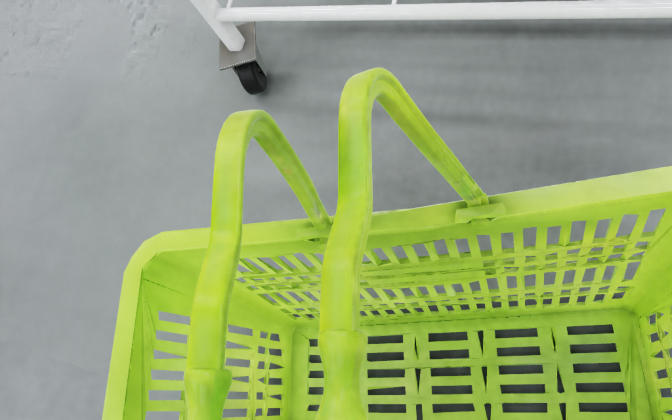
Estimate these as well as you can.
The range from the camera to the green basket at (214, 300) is 13 centimetres.
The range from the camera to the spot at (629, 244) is 28 centimetres.
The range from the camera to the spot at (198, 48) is 63 centimetres.
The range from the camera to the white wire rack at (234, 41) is 51 centimetres.
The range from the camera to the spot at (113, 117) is 63 centimetres.
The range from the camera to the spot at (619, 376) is 37 centimetres.
